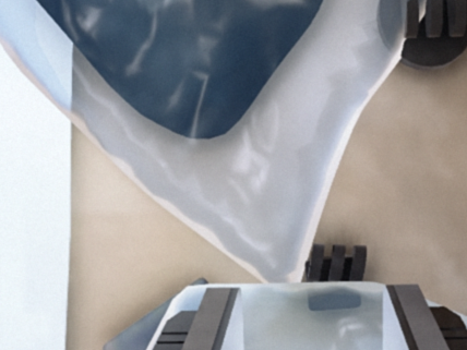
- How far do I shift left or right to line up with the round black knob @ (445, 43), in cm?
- Roughly 3.5 cm to the right.
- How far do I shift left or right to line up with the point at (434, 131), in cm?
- Roughly 3.4 cm to the right.
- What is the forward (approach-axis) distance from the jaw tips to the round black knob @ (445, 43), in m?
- Estimated 0.055 m.
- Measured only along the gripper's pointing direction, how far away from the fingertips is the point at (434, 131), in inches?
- About 2.4 in, forward only.
